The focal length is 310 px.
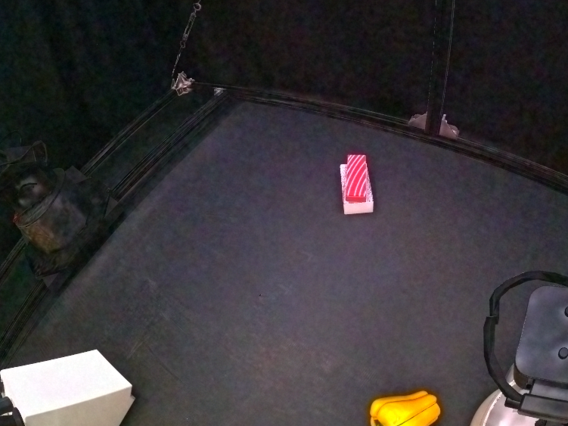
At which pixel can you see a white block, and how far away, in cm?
[69,421], 20.9 cm

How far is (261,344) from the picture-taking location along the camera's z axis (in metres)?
0.31

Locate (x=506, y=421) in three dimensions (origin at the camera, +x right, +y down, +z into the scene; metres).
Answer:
(0.209, 0.202, 0.199)

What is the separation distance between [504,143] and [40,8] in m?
0.83

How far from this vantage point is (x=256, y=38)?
500mm

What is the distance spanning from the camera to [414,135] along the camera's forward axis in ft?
1.49

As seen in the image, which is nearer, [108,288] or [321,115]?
[108,288]

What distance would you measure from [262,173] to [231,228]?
4.04 inches

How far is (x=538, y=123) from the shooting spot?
31.3cm

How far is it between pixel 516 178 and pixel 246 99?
0.52 m

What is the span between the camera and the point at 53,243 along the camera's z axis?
0.41 meters

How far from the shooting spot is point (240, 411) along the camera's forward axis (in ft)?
0.89

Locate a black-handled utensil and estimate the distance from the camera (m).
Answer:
(15,417), 0.162 m

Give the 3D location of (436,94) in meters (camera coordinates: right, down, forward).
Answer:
(0.209, -0.166, 0.377)

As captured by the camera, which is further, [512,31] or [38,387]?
[512,31]

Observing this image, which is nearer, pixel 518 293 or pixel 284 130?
pixel 518 293

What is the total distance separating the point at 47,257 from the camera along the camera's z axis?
0.42m

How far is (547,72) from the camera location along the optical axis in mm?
258

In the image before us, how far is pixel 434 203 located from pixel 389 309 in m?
0.16
